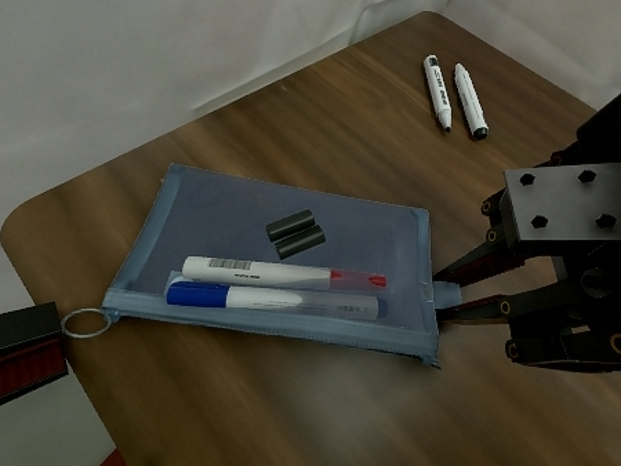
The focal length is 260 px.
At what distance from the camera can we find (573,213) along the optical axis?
7.4 centimetres

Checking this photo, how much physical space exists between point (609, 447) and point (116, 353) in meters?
0.34

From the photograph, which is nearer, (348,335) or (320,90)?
(348,335)

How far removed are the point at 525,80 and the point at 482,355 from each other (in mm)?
390

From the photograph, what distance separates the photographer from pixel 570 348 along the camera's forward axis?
0.312 feet

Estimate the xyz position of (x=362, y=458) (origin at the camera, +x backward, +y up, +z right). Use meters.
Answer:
(-0.175, -0.137, 0.034)

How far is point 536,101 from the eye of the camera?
1.064ft

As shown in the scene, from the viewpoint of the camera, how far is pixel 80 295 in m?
0.20

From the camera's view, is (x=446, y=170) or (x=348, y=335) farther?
(x=446, y=170)

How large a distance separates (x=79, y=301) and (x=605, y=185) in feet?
0.93

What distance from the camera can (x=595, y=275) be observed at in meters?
0.09

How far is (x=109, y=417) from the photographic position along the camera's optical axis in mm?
177

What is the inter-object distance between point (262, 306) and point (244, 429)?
72 millimetres

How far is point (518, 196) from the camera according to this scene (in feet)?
0.27

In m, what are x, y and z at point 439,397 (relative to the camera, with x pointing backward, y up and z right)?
(-0.189, -0.112, 0.092)

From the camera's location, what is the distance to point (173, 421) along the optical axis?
177mm

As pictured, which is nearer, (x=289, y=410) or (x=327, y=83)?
(x=289, y=410)

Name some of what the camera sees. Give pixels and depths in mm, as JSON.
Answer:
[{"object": "red-capped white marker", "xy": [213, 272], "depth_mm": 189}, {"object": "translucent blue pencil case", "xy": [203, 201], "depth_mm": 218}, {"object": "blue-capped white marker", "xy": [232, 298], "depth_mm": 183}]
